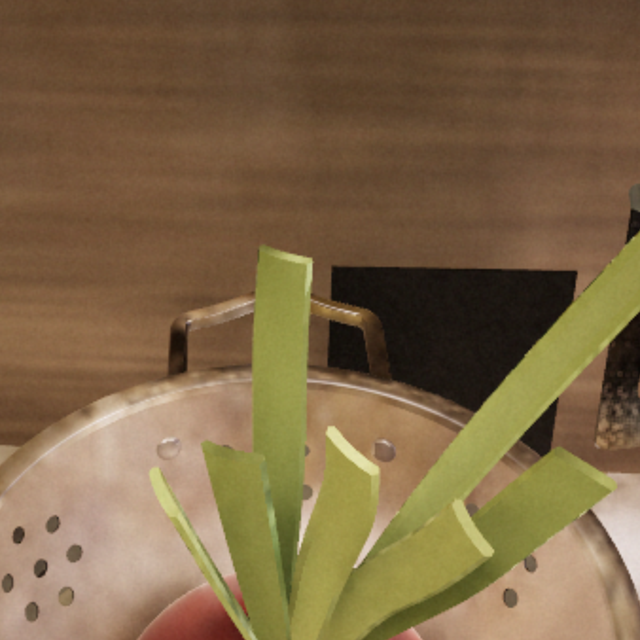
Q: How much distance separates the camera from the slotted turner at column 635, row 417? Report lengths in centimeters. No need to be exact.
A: About 20 centimeters from the camera.
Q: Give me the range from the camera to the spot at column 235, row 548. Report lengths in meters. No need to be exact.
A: The camera is 0.15 meters from the spot at column 235, row 548.
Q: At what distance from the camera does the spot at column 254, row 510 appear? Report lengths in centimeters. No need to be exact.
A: Roughly 14 centimeters from the viewpoint.
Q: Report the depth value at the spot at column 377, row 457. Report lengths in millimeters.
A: Estimated at 213 millimeters.
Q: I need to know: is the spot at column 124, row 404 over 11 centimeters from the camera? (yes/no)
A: Yes.
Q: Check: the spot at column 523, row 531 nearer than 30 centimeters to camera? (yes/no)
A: Yes.
